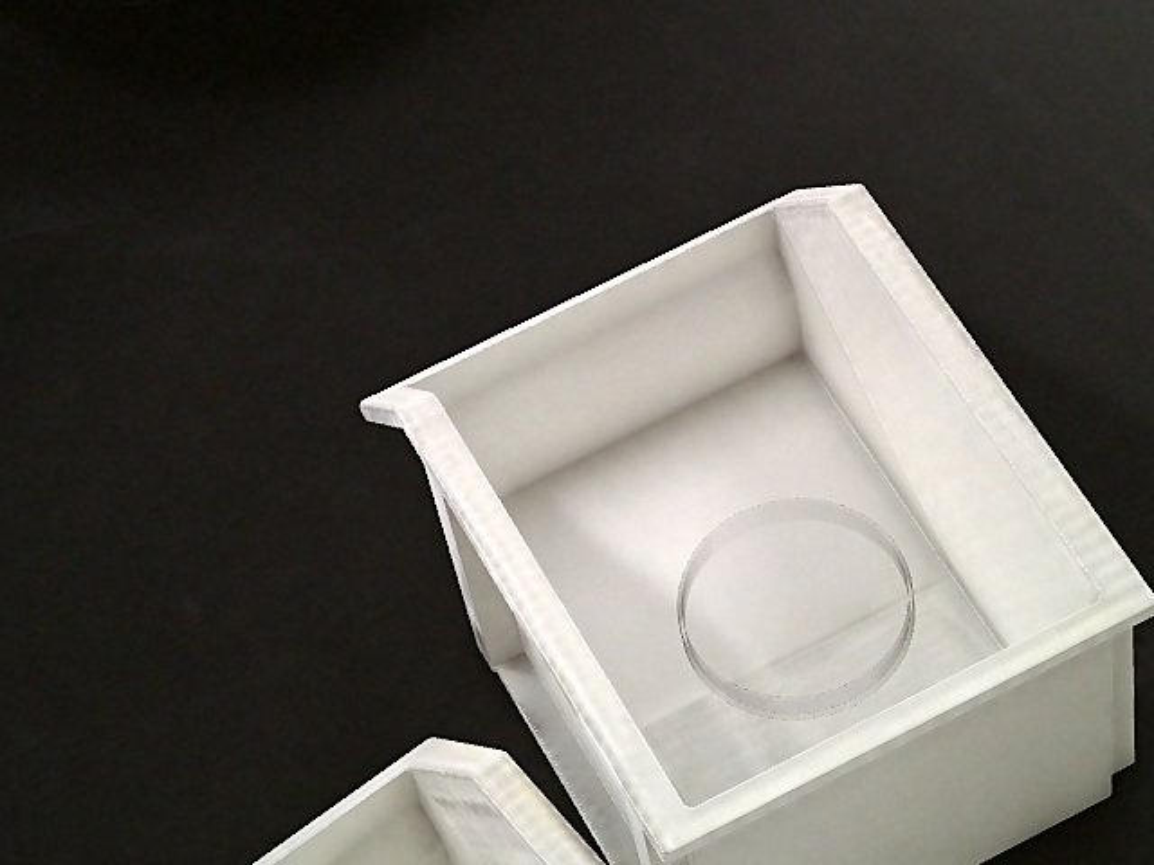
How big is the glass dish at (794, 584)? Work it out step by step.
Real size ≈ 7.6 cm
Opposite edges: (677, 610), (914, 610)
Apparent size = 914 − 677 = 237 px
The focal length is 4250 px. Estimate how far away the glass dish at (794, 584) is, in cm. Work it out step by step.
Distance from the camera = focal length × real size / apparent size = 4250 × 7.6 / 237 = 136.3 cm
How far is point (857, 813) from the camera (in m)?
1.224
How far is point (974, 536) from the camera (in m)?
1.298
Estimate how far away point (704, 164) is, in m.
1.446
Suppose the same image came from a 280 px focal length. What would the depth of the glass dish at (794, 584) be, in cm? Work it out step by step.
Distance from the camera = focal length × real size / apparent size = 280 × 7.6 / 237 = 9.0 cm
